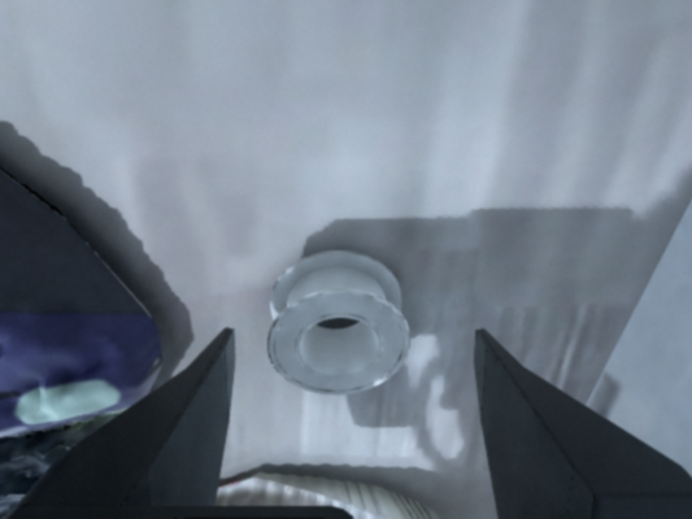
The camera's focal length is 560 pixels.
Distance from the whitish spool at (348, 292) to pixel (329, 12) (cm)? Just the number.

7.8

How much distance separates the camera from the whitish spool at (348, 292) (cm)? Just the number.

16.9

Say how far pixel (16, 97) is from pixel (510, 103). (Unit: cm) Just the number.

13.8

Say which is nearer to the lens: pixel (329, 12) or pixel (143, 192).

pixel (329, 12)

